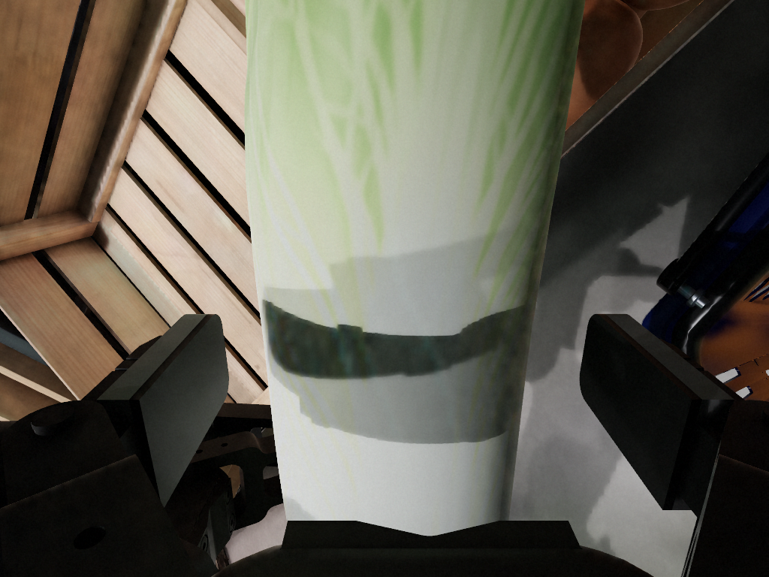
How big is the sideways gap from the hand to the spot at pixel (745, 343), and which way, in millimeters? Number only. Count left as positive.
-300

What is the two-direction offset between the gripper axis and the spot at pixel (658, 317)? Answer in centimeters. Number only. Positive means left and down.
-17.7, 7.2

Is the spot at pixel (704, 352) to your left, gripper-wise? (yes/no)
no

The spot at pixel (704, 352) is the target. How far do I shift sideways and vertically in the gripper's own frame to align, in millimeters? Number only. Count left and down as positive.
-219, 102

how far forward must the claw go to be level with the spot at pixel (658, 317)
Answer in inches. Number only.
7.0

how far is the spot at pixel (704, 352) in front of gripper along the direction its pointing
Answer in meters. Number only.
0.185

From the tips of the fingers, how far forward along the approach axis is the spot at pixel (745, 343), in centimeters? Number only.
24.8

